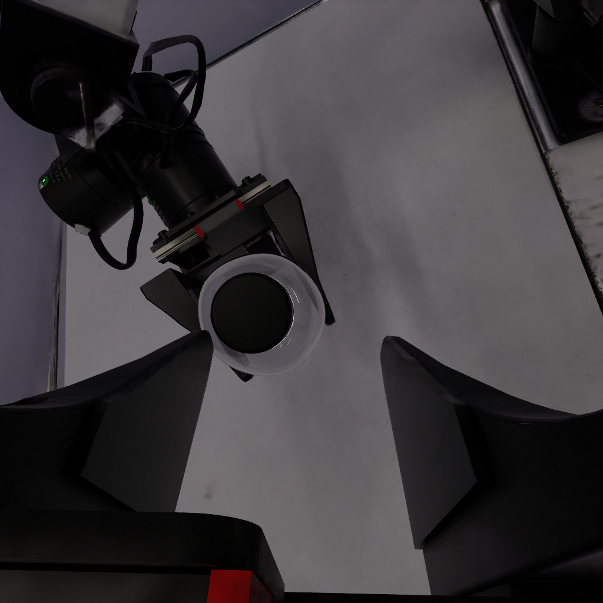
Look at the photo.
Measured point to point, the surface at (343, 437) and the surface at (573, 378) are 0.223m apart.
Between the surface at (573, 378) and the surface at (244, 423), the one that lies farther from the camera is the surface at (244, 423).
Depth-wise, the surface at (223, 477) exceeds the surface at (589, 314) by 0.118m.
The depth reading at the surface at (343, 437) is 0.429m.
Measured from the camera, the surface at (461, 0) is 0.477m away.
